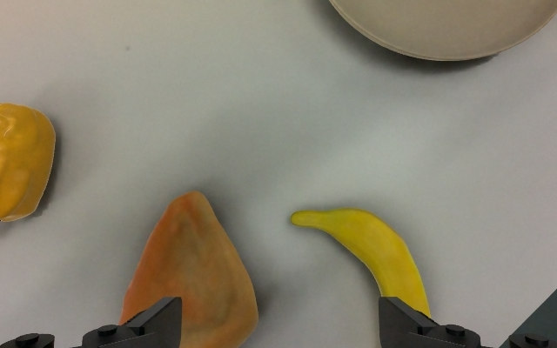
Operator: Q: in the gripper frame, how should the end effector translate to align with point [36, 262]?
A: left by 19.2 cm, up by 0.7 cm
B: right by 19.2 cm, up by 0.7 cm
Robot: A
Operator: Which one's closer to my fingers, point [520, 62] or the yellow banana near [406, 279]?
A: point [520, 62]
B: the yellow banana
Robot: B
Operator: find the forward offset of point [100, 169] from the fingertips along the tool axis
A: 10.1 cm
B: 14.8 cm
C: 6.9 cm
D: 21.7 cm
Robot: A
Operator: How far in the gripper's pointing direction does point [36, 262] lie beyond the fingertips?
A: 15.3 cm
B: 10.2 cm
Robot: B
Operator: Horizontal and vertical move so the jaws point at point [100, 169]?
A: left by 14.6 cm, down by 8.1 cm
B: right by 14.6 cm, down by 8.1 cm
C: left by 14.6 cm, up by 8.1 cm
D: right by 14.6 cm, up by 8.1 cm
Robot: C
